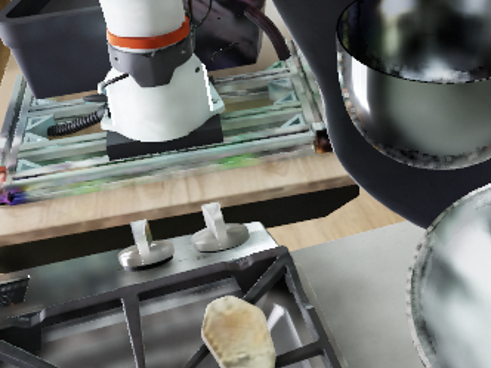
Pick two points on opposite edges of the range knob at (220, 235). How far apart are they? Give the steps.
True size ≈ 3.7 cm
Endpoints: (220, 211), (220, 251)
Apparent size = 251 − 211 = 40 px
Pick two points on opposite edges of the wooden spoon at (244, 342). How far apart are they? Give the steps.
True size ≈ 4.6 cm
Endpoints: (211, 353), (270, 335)
Apparent size = √((270 − 211)² + (353 − 335)²) = 62 px
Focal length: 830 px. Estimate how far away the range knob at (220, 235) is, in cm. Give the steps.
Depth = focal length × true size / apparent size = 830 × 3.7 / 40 = 76.8 cm
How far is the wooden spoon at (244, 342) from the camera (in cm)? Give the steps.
Depth = focal length × true size / apparent size = 830 × 4.6 / 62 = 61.6 cm
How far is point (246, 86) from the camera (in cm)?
141.7
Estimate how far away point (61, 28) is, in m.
1.302
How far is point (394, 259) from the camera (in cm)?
79.7
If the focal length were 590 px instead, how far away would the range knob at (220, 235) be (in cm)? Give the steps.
Depth = focal length × true size / apparent size = 590 × 3.7 / 40 = 54.6 cm
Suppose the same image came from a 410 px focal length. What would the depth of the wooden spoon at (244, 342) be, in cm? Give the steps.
Depth = focal length × true size / apparent size = 410 × 4.6 / 62 = 30.4 cm
